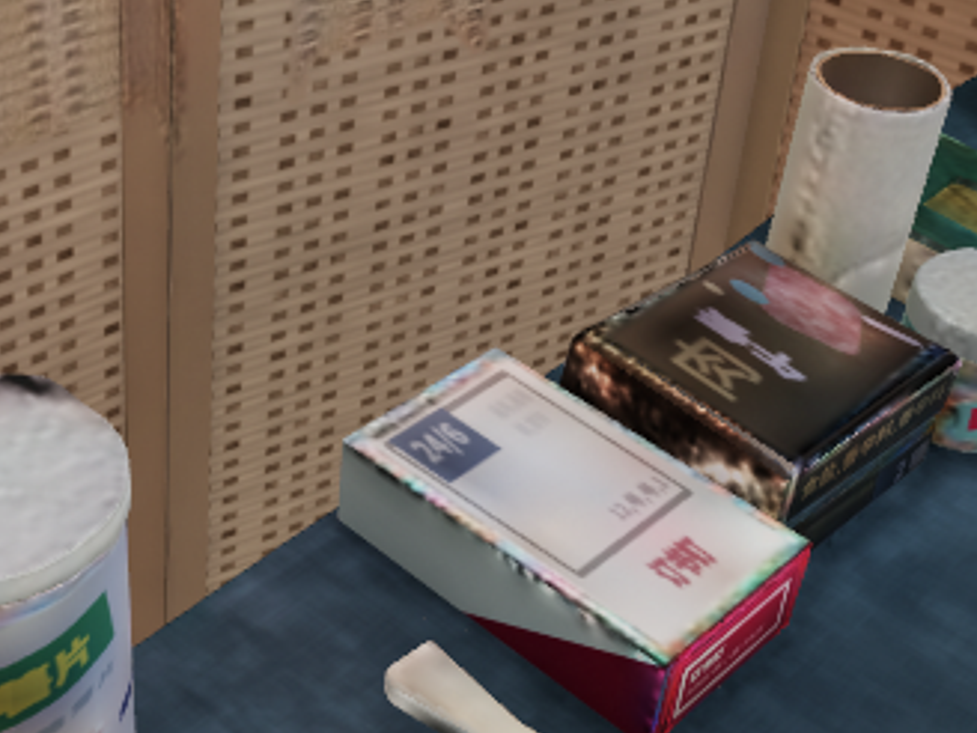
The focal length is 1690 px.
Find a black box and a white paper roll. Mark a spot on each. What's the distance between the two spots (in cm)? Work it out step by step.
Black box: pixel (743, 341), depth ~ 52.5 cm
White paper roll: pixel (859, 207), depth ~ 56.1 cm
Difference across the image ~ 6.6 cm
Depth difference = 56.1 - 52.5 = 3.6 cm
Straight-line distance = sqrt(difference across the image**2 + depth difference**2) = sqrt(6.6**2 + 3.6**2) = 7.5 cm
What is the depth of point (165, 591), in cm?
125.7
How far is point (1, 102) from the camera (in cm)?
93.1
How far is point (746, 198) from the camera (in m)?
1.33
